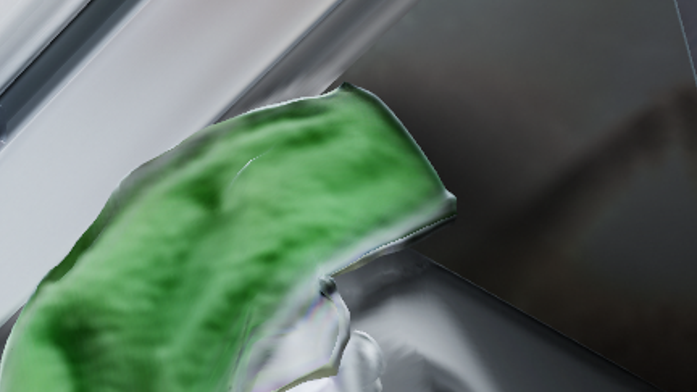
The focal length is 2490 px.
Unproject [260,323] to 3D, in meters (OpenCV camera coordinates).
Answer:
(-0.022, 0.032, 0.632)

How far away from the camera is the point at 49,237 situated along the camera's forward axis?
781 millimetres

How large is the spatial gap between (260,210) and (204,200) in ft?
0.089

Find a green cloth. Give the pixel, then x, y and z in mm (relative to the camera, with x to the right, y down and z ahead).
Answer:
(189,331), at (-42, 35, 650)

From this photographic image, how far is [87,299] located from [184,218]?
0.113 ft

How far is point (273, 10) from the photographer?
2.377 feet

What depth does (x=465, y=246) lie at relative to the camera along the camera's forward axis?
77.1 cm

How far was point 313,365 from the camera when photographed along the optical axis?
623mm

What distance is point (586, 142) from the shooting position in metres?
0.741

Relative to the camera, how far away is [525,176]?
75.1cm

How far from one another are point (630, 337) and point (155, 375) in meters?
0.209

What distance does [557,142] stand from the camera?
29.18 inches

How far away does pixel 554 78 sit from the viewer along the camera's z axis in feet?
2.372

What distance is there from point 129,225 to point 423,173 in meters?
0.083

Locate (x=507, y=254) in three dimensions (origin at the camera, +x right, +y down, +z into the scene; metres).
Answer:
(0.049, 0.018, 0.774)
